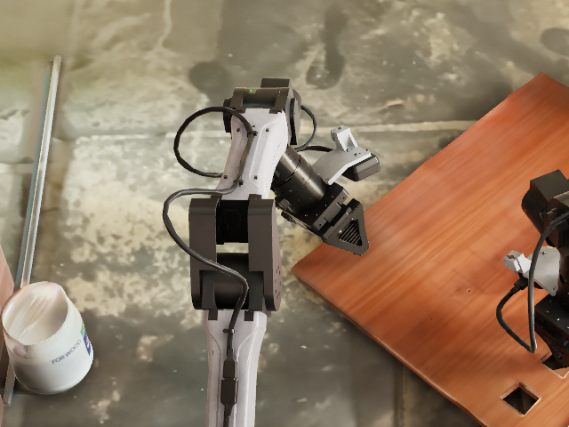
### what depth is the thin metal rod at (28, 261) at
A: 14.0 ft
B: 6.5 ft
B

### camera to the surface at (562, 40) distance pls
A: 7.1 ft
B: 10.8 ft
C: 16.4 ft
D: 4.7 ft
A

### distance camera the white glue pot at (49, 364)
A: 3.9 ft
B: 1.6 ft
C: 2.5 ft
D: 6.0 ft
D

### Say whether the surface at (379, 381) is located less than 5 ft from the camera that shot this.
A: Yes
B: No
B

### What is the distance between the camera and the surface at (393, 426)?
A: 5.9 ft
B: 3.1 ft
A

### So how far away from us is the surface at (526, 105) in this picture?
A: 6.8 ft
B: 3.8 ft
A

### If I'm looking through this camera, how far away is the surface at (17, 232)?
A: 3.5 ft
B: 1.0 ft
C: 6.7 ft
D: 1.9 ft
C

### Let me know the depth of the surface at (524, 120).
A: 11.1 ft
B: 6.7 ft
B

